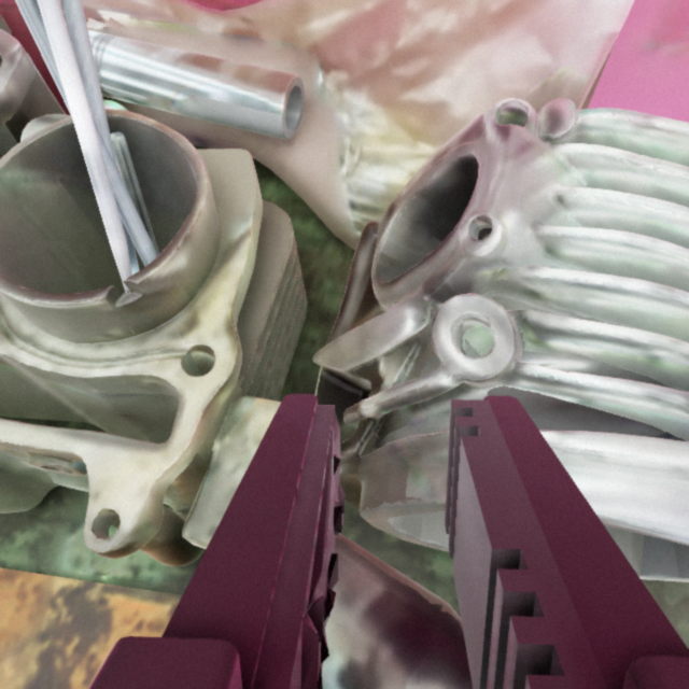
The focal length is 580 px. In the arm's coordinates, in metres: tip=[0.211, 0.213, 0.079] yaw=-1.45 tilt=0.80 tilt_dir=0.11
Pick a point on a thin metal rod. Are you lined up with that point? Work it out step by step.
Thin metal rod: pixel (138, 233)
Where the gripper would land if lowered straight down: (378, 567)
Error right in the picture ~ -0.075 m
Error up in the picture ~ 0.091 m
Picture right, in the arm's axes = (cos(yaw), sin(yaw)) = (cos(-1.45), sin(-1.45)) = (0.121, -0.993)
Picture up, in the arm's axes = (-sin(yaw), cos(yaw)) = (0.993, 0.121)
Move = error right * picture right + error up * picture up = -0.075 * (0.121, -0.993) + 0.091 * (0.993, 0.121) = (0.081, 0.085) m
Target = tip + move = (0.211, 0.213) + (0.081, 0.085) = (0.292, 0.298) m
Distance to move = sqrt(0.081**2 + 0.085**2) = 0.117 m
Lined up (within 0.02 m)? 0.117 >= 0.02, so no
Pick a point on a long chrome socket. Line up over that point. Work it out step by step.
Long chrome socket: pixel (132, 69)
Where the gripper would land if lowered straight down: (378, 567)
Error right in the picture ~ -0.096 m
Error up in the picture ~ 0.175 m
Picture right, in the arm's axes = (cos(yaw), sin(yaw)) = (cos(-1.45), sin(-1.45)) = (0.121, -0.993)
Picture up, in the arm's axes = (-sin(yaw), cos(yaw)) = (0.993, 0.121)
Move = error right * picture right + error up * picture up = -0.096 * (0.121, -0.993) + 0.175 * (0.993, 0.121) = (0.162, 0.117) m
Target = tip + move = (0.211, 0.213) + (0.162, 0.117) = (0.373, 0.330) m
Distance to move = sqrt(0.162**2 + 0.117**2) = 0.200 m
Lined up before the move (within 0.02 m)? 0.200 >= 0.02, so no
